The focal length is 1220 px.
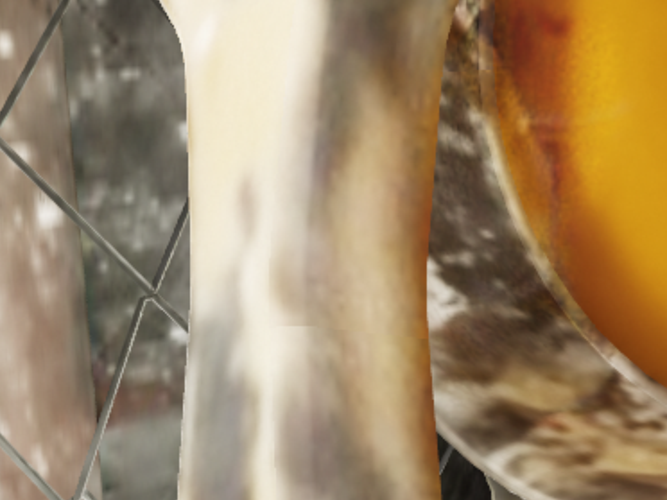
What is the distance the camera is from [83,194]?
53.5 cm

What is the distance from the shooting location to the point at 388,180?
4.29 inches

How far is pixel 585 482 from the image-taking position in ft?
0.842

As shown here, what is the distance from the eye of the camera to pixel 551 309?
1.065 feet

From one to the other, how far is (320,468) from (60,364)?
433mm

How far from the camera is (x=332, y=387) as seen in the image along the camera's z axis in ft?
0.336

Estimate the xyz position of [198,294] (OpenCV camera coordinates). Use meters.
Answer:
(-0.013, 0.004, 0.115)

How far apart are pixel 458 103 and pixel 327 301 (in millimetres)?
237

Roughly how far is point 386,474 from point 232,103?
37mm

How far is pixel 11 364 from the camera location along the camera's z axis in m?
0.502

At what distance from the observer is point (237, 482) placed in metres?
0.105

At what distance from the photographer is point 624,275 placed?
1.024ft

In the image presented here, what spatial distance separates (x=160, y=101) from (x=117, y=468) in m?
0.172

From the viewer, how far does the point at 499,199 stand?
1.107 ft

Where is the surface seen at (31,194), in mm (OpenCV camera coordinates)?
(-125, -23, 496)

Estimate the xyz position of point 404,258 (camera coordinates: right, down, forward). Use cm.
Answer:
(0.6, 0.1, 11.0)

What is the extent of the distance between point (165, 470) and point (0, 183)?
171 millimetres
